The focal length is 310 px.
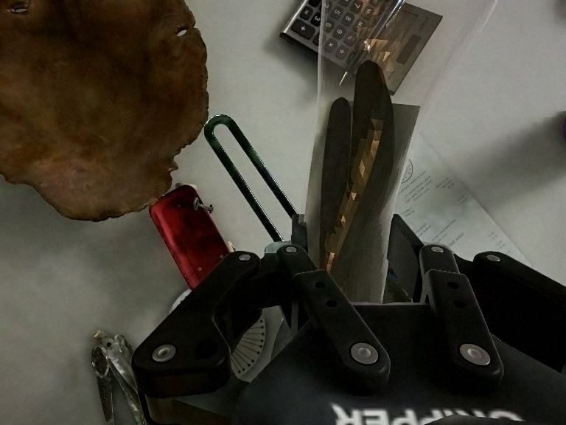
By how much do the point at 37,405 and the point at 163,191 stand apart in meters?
0.26

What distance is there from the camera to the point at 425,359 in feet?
0.26

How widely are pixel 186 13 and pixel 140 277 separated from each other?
265 mm

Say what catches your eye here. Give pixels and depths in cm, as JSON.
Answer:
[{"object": "silver pot", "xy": [212, 143], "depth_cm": 22.5}]

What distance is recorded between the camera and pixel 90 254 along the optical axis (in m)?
0.33

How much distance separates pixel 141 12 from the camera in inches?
12.19

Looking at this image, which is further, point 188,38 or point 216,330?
point 188,38

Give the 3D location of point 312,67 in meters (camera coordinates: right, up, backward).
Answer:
(0.034, 0.163, -0.353)

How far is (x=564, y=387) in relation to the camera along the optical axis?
0.234 feet

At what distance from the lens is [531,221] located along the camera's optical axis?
13.60 inches

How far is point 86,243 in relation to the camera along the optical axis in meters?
0.33

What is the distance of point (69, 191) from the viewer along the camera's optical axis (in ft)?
0.98

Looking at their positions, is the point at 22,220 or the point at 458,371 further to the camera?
the point at 22,220

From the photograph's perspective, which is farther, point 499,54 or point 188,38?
point 499,54

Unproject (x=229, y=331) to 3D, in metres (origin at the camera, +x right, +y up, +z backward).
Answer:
(-0.018, -0.040, -0.105)

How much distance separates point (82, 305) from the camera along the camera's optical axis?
0.33m

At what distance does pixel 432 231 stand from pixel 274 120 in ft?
0.69

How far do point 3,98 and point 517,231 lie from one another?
21.79 inches
